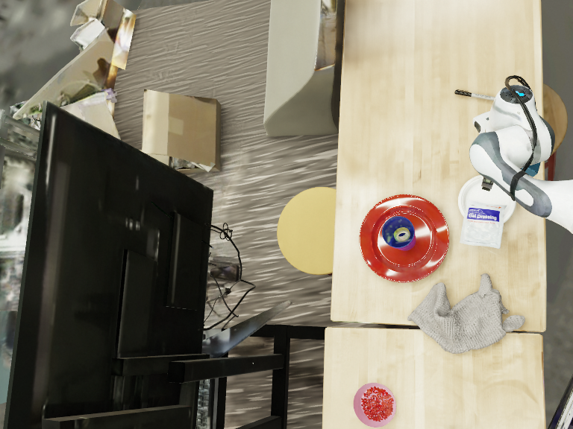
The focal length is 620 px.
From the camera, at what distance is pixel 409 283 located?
1.784 meters

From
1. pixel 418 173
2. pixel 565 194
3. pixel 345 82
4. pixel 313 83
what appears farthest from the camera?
pixel 313 83

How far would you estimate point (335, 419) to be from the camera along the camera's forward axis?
69.83 inches

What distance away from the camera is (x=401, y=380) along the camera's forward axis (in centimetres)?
174.0

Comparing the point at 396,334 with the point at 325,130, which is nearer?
the point at 396,334

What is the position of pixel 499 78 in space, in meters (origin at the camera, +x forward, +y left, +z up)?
(1.819, -0.627, 0.401)

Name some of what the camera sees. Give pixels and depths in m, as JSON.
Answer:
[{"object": "blue cup", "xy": [386, 228], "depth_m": 1.714}, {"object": "grey cloth", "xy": [485, 305], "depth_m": 1.685}, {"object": "cardboard box", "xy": [171, 124], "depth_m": 2.903}, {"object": "pink bowl", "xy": [359, 395], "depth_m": 1.749}]

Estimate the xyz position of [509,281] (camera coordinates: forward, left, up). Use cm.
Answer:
(170.5, -61.4, -18.4)

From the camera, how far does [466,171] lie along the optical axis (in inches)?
70.70

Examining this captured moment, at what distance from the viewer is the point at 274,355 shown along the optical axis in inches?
101.31

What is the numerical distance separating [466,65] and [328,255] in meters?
0.794

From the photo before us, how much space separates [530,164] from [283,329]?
158.6cm

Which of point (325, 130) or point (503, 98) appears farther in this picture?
point (325, 130)

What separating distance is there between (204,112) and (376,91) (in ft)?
4.133

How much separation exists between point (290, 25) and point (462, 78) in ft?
2.986

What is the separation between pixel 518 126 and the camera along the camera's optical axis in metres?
1.361

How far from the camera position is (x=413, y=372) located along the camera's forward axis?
5.690ft

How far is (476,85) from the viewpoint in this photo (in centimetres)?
183.5
